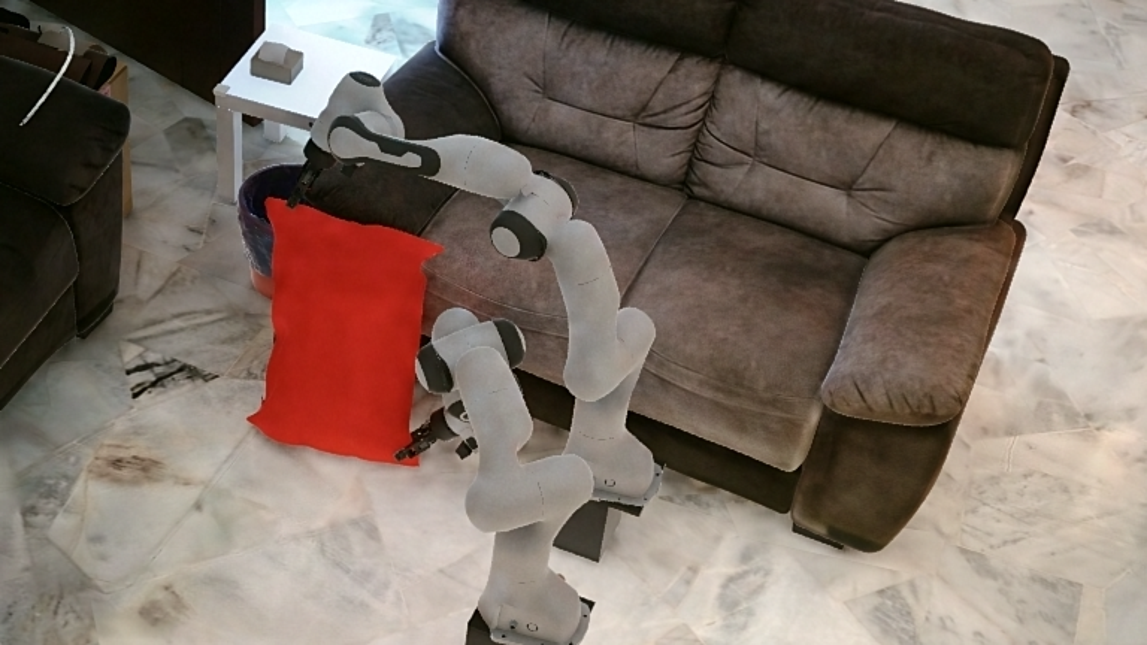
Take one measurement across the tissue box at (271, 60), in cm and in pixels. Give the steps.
Physical size ≈ 12.9 cm
Edges: (252, 55), (303, 69)
Apparent size = √((303 - 252)² + (69 - 55)²) = 53 px
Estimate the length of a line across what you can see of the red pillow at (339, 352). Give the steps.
Physical size ≈ 53.6 cm
Edges: (328, 452), (354, 222)
Apparent size = √((354 - 328)² + (452 - 222)²) = 231 px
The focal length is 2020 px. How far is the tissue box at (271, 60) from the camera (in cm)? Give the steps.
Depth = focal length · physical size / apparent size = 2020 · 12.9 / 53 = 491.7 cm
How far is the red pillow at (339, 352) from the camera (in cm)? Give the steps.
Depth = focal length · physical size / apparent size = 2020 · 53.6 / 231 = 468.7 cm
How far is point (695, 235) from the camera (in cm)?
457.5
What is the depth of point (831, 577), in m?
4.47
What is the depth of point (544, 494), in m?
3.77
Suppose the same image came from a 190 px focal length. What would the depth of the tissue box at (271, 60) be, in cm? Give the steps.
Depth = focal length · physical size / apparent size = 190 · 12.9 / 53 = 46.2 cm
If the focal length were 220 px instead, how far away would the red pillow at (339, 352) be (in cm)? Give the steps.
Depth = focal length · physical size / apparent size = 220 · 53.6 / 231 = 51.0 cm
